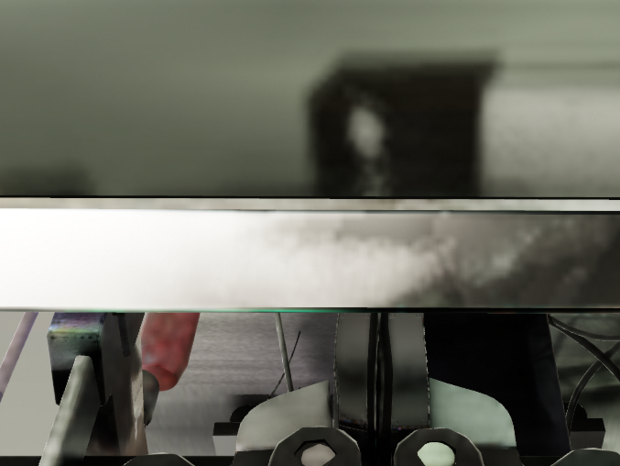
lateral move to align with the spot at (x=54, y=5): left by 5.2 cm
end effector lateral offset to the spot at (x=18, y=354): left by 10.1 cm
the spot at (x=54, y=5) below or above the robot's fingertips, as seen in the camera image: above
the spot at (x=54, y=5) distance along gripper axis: 1.4 cm
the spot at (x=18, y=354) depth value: 24.7 cm
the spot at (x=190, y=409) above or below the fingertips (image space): below
